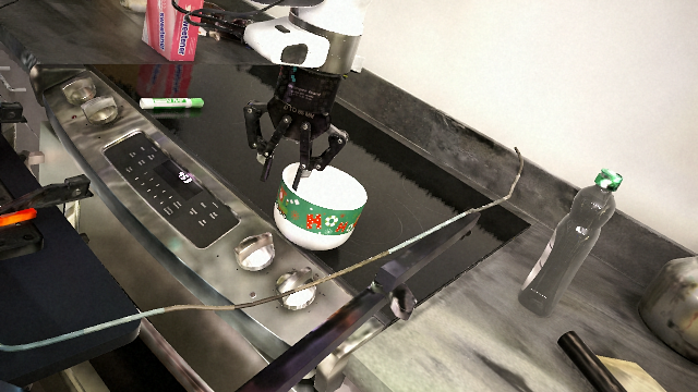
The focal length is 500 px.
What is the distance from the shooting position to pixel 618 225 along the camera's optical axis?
958 mm

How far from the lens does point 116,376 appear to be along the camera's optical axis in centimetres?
96.6

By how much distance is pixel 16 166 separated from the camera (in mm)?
646

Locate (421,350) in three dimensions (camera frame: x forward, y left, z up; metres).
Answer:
(0.609, -0.089, -0.190)

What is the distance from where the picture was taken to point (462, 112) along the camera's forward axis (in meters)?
1.137

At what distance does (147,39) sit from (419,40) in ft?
2.134

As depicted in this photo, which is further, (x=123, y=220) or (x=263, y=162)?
(x=123, y=220)

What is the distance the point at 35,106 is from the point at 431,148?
0.872 m

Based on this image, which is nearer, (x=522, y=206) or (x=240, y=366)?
(x=240, y=366)

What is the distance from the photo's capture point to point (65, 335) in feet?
1.118

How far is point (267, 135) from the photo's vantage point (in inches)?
38.20

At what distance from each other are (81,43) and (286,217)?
0.744m

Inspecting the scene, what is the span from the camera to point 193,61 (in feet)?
3.945

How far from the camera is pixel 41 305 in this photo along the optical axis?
481 mm

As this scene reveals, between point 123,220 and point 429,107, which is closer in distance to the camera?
point 123,220

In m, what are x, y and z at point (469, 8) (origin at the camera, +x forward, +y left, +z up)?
(1.079, -0.262, 0.410)

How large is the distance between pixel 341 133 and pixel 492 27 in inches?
23.13
